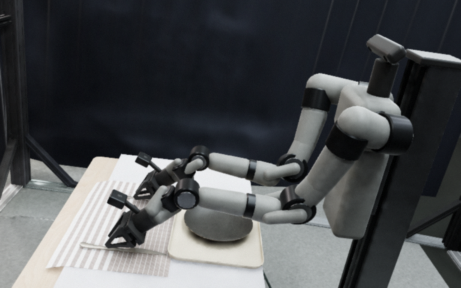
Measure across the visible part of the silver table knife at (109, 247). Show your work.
Actual size ≈ 22.7 cm
Endpoints: (79, 244), (165, 253)
Size in pixels = sqrt((165 - 79)^2 + (253 - 244)^2) = 86 px
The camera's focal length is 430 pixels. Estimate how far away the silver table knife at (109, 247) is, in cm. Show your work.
Distance from the camera = focal length * actual size / size in pixels = 430 * 22.7 / 86 = 113.5 cm
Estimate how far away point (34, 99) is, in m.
2.650
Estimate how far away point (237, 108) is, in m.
2.666
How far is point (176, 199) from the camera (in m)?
1.062
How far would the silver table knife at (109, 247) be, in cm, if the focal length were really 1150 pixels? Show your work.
Distance from the camera = focal length * actual size / size in pixels = 1150 * 22.7 / 86 = 303.5 cm
